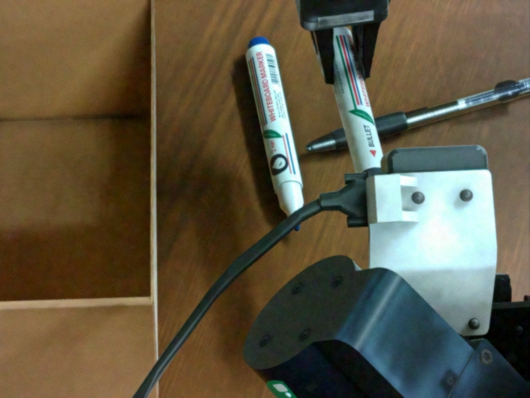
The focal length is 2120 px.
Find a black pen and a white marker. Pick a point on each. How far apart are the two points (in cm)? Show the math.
Black pen: pixel (399, 119), depth ≈ 114.2 cm
White marker: pixel (289, 176), depth ≈ 111.5 cm
Offset across the image ≈ 6.7 cm
Depth offset = 114.2 - 111.5 = 2.7 cm
Total distance = √(offset across the image² + depth offset²) = √(6.7² + 2.7²) = 7.2 cm
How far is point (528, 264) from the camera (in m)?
1.101
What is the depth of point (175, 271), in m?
1.098
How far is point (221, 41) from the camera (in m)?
1.188
